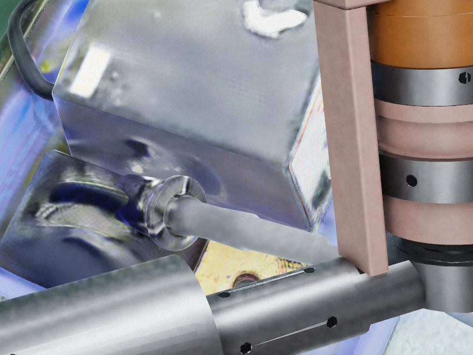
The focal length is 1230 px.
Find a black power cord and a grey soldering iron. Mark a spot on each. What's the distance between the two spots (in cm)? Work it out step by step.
Black power cord: at (32, 80), depth ≈ 78.0 cm
Grey soldering iron: at (295, 242), depth ≈ 62.8 cm
Offset across the image ≈ 18.1 cm
Depth offset = 78.0 - 62.8 = 15.2 cm
Distance = sqrt(offset across the image^2 + depth offset^2) = sqrt(18.1^2 + 15.2^2) = 23.6 cm
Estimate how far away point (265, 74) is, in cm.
69.6
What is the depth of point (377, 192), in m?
0.43
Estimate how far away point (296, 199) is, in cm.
72.0
